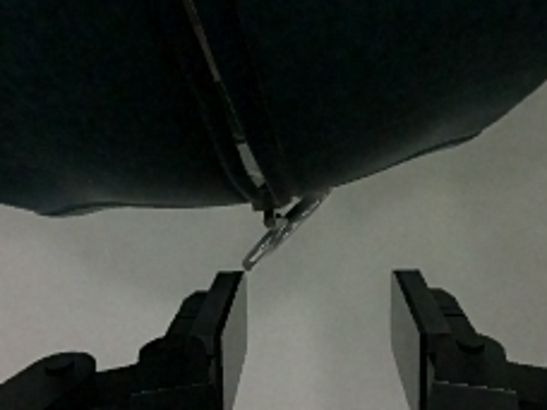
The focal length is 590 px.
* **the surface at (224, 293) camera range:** 14 centimetres
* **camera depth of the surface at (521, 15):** 6 centimetres
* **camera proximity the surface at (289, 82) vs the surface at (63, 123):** The surface at (289, 82)
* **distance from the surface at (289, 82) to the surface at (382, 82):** 1 centimetre
